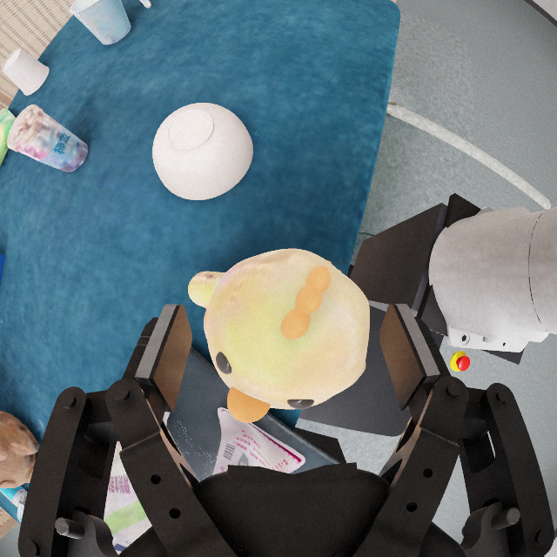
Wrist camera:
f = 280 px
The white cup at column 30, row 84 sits 11.1in from the camera.
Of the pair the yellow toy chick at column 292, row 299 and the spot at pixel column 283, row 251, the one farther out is the spot at pixel column 283, row 251.
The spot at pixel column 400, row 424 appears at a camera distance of 35.4in.
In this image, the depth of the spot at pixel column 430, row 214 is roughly 12.9in.
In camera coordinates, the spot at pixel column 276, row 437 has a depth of 11.6in.
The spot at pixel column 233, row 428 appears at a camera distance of 10.2in.
